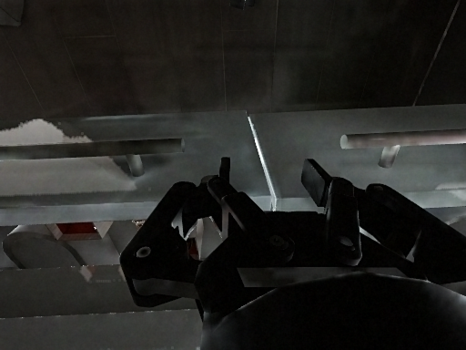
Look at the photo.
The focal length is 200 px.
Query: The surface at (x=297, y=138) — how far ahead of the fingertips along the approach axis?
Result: approx. 0.090 m
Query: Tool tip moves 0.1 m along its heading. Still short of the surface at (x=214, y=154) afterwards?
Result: no
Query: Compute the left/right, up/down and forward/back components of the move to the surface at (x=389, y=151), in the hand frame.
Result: right by 0.110 m / up by 0.008 m / forward by 0.011 m
